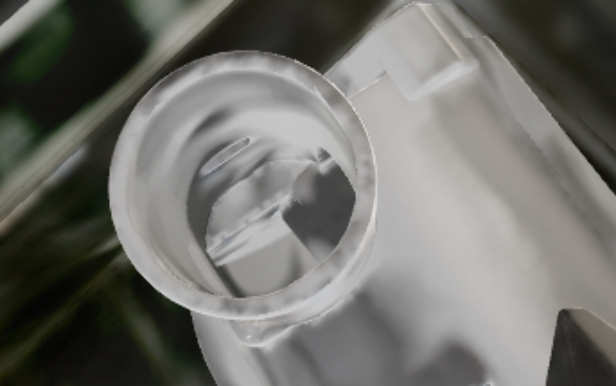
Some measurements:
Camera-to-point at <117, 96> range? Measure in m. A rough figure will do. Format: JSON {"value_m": 0.17}
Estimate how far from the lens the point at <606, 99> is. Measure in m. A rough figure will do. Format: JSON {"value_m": 0.22}
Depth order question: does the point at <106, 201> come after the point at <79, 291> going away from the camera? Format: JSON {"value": false}
